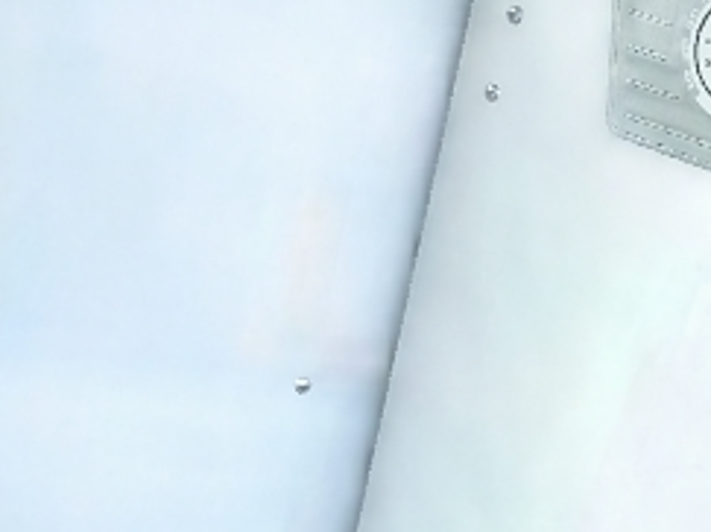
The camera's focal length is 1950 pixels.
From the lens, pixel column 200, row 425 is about 793 millimetres away.
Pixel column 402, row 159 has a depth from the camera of 781 millimetres.
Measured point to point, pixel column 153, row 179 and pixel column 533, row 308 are 155 millimetres apart.
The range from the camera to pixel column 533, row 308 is 756 millimetres.
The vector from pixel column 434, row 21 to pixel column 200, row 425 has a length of 188 millimetres.
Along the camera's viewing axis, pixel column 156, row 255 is 762 millimetres out.
